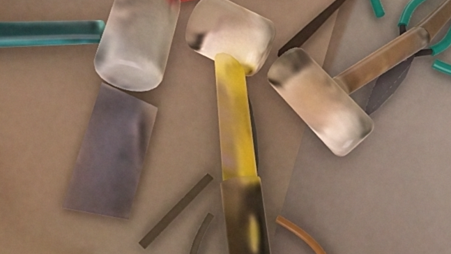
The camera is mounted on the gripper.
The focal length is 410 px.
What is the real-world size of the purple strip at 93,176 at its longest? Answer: 3.6 in
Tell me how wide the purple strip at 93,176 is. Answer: 1.9 in
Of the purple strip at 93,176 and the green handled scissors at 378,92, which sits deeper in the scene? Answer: the green handled scissors
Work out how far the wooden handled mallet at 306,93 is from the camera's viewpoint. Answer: 11.7 in
